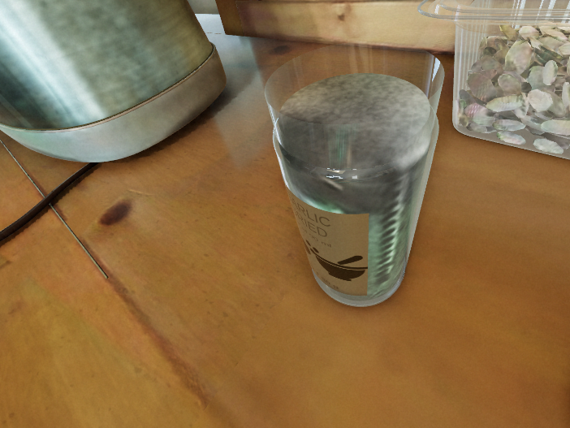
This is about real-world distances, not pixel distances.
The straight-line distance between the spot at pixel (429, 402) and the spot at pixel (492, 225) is 8.0 centimeters.
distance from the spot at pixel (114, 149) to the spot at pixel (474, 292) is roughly 23.6 centimeters
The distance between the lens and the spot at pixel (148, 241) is 16.2 centimeters.
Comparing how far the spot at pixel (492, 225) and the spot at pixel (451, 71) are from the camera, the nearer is the spot at pixel (492, 225).
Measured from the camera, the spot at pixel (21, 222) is 19.1 centimeters away.
